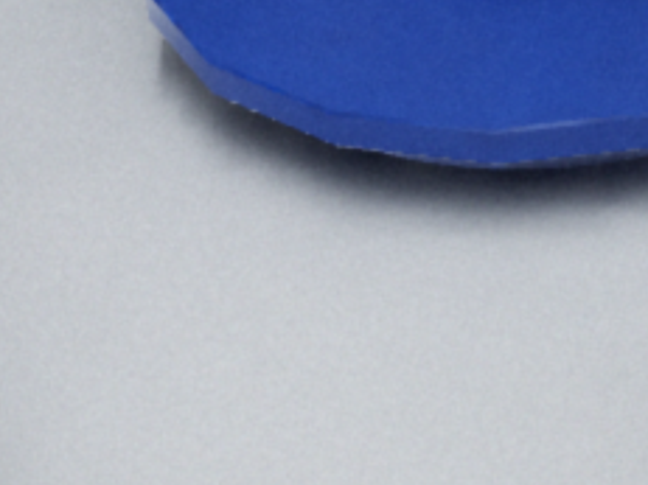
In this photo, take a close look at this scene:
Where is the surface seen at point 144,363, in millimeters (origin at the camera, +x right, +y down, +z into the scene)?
(-14, 10, 398)

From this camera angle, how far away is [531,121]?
0.404m

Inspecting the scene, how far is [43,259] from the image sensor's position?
412 millimetres

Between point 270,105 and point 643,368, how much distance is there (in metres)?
0.043

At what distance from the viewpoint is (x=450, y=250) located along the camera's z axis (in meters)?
0.407

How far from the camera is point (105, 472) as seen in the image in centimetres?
38.7

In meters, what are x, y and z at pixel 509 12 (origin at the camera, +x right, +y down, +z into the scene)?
(0.016, -0.019, 0.418)

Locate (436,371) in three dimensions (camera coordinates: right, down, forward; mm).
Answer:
(9, 10, 393)

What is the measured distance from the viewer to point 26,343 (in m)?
0.403

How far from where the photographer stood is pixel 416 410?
0.389 meters

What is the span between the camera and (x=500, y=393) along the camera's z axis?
390 millimetres

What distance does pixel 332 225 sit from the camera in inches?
16.21

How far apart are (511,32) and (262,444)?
0.048 metres

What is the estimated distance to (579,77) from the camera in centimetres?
40.9
